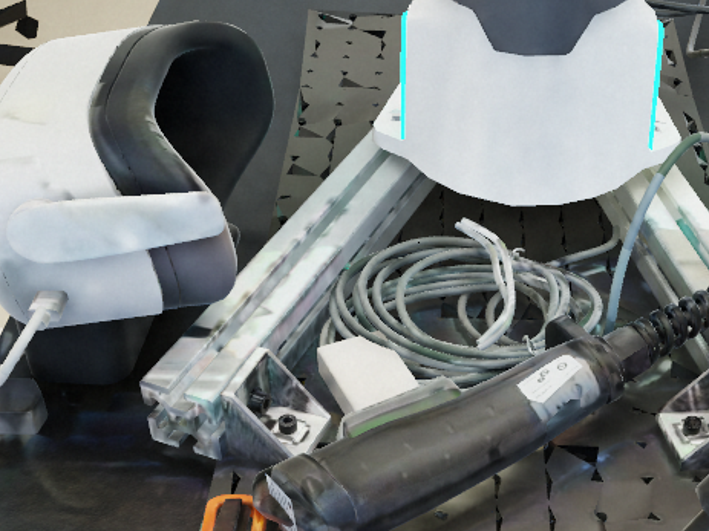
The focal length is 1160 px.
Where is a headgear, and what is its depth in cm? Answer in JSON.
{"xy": [118, 202], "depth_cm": 50.4}
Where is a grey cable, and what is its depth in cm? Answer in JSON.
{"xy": [663, 167], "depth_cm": 56.1}
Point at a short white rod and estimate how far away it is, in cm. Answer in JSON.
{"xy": [13, 358], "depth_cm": 51.5}
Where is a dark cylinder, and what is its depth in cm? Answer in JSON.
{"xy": [392, 438], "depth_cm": 51.8}
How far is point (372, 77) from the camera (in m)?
0.875
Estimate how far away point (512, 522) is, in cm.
55.0
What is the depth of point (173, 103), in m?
0.666
